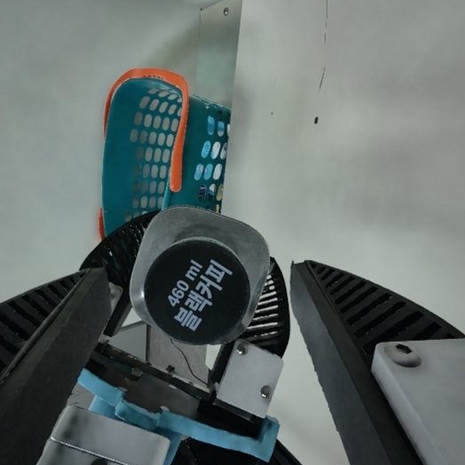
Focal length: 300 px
fingertips to point (x=277, y=455) under 70 cm?
Yep
fingertips to point (x=341, y=456) under 38 cm?
Yep
fingertips to point (x=202, y=202) under 70 cm?
Yep
